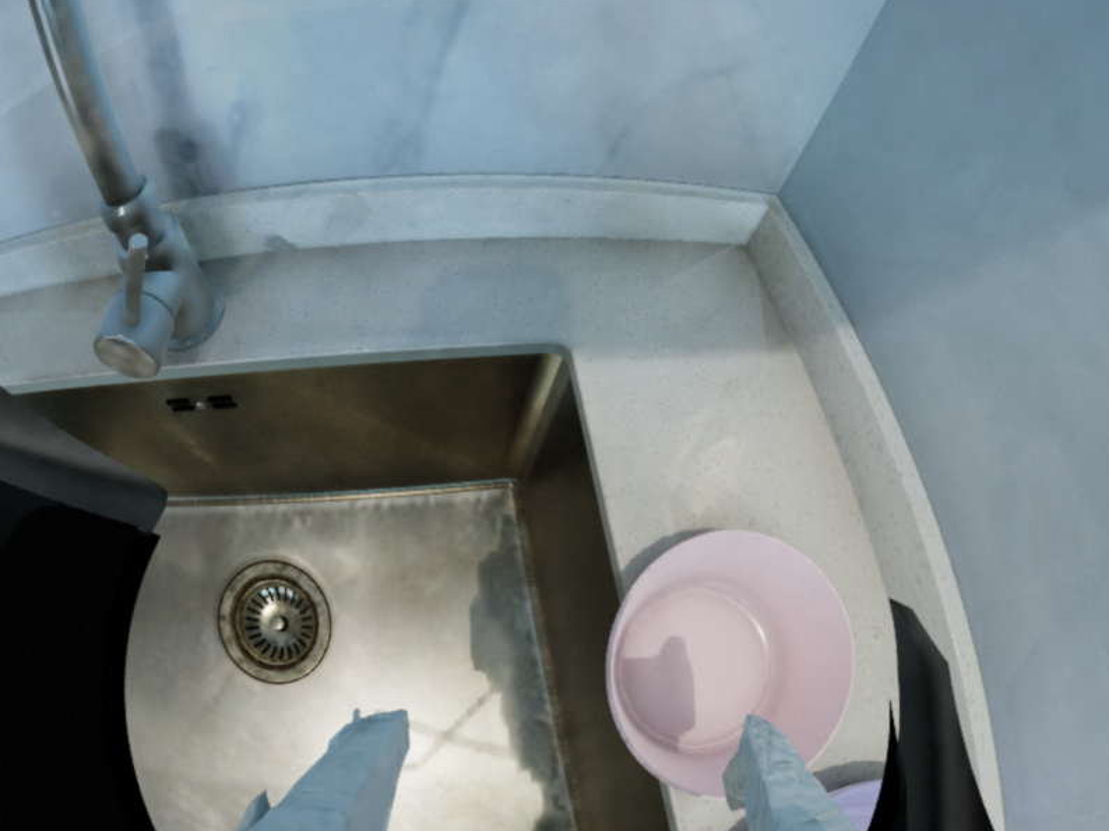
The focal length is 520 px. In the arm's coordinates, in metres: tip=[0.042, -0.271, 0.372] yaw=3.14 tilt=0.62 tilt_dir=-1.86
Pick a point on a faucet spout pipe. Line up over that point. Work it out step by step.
Faucet spout pipe: pixel (119, 173)
Where the gripper would land: (502, 690)
Gap right in the image ≈ -0.219 m
Gap up in the image ≈ 0.188 m
Image right, in the arm's axes = (cos(yaw), sin(yaw)) = (cos(3.14), sin(3.14)) = (-1.000, 0.002)
Image up, in the arm's axes = (-sin(yaw), cos(yaw)) = (-0.002, -1.000)
Move = gap right · image right + gap up · image up = -0.219 · (-1.000, 0.002) + 0.188 · (-0.002, -1.000) = (0.219, -0.188) m
Goal = tip + move = (0.042, -0.271) + (0.219, -0.188) = (0.261, -0.459) m
Distance to move = √(0.219² + (-0.188)²) = 0.289 m
Already lined up (within 0.02 m)? 0.289 ≥ 0.02, so no
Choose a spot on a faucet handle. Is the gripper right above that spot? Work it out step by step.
Faucet handle: pixel (116, 341)
Where the gripper would land: (502, 690)
Gap right in the image ≈ -0.217 m
Gap up in the image ≈ 0.133 m
Image right, in the arm's axes = (cos(yaw), sin(yaw)) = (cos(3.14), sin(3.14)) = (-1.000, 0.002)
Image up, in the arm's axes = (-sin(yaw), cos(yaw)) = (-0.002, -1.000)
Move = gap right · image right + gap up · image up = -0.217 · (-1.000, 0.002) + 0.133 · (-0.002, -1.000) = (0.217, -0.133) m
Goal = tip + move = (0.042, -0.271) + (0.217, -0.133) = (0.259, -0.404) m
Distance to move = √(0.217² + (-0.133)²) = 0.255 m
Lined up (within 0.02 m)? 0.255 ≥ 0.02, so no
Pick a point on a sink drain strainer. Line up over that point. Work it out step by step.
Sink drain strainer: pixel (270, 640)
Where the gripper would land: (502, 690)
Gap right in the image ≈ -0.213 m
Gap up in the image ≈ 0.016 m
Image right, in the arm's axes = (cos(yaw), sin(yaw)) = (cos(3.14), sin(3.14)) = (-1.000, 0.002)
Image up, in the arm's axes = (-sin(yaw), cos(yaw)) = (-0.002, -1.000)
Move = gap right · image right + gap up · image up = -0.213 · (-1.000, 0.002) + 0.016 · (-0.002, -1.000) = (0.213, -0.016) m
Goal = tip + move = (0.042, -0.271) + (0.213, -0.016) = (0.255, -0.287) m
Distance to move = √(0.213² + (-0.016)²) = 0.214 m
Already lined up (within 0.02 m)? 0.214 ≥ 0.02, so no
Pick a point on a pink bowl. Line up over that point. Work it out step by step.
Pink bowl: pixel (697, 671)
Where the gripper would land: (502, 690)
Gap right in the image ≈ 0.081 m
Gap up in the image ≈ 0.017 m
Image right, in the arm's axes = (cos(yaw), sin(yaw)) = (cos(3.14), sin(3.14)) = (-1.000, 0.002)
Image up, in the arm's axes = (-sin(yaw), cos(yaw)) = (-0.002, -1.000)
Move = gap right · image right + gap up · image up = 0.081 · (-1.000, 0.002) + 0.017 · (-0.002, -1.000) = (-0.081, -0.017) m
Goal = tip + move = (0.042, -0.271) + (-0.081, -0.017) = (-0.039, -0.288) m
Distance to move = √((-0.081)² + (-0.017)²) = 0.083 m
Already lined up (within 0.02 m)? 0.083 ≥ 0.02, so no
